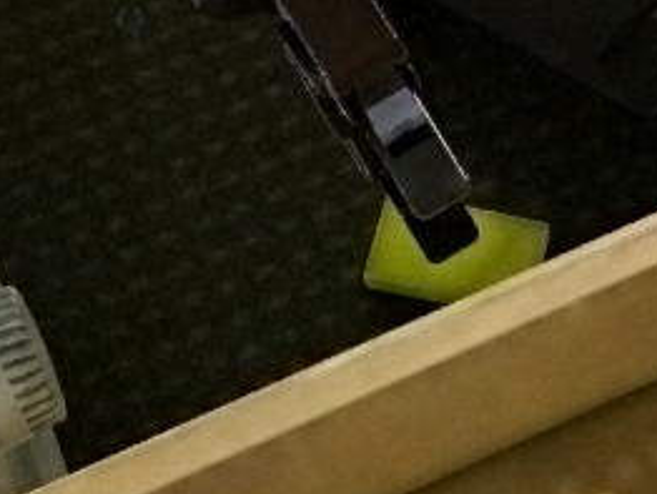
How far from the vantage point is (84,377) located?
1502 mm

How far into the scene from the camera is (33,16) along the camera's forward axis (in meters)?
1.619

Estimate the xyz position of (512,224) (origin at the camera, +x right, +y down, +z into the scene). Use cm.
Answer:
(12.5, -1.5, 149.1)

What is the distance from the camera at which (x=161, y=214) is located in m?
1.546

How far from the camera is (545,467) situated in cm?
87.0

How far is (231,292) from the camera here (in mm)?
1517

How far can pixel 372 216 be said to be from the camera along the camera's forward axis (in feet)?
5.017

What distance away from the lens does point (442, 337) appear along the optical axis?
767 millimetres

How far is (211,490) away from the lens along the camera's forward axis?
0.776 m

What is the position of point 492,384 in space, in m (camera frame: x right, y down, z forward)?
(0.060, 0.050, 0.805)

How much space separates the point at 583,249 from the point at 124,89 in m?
0.853

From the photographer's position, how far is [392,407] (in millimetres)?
781

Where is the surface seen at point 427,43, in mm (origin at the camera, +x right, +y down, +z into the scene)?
(71, -145, 1579)
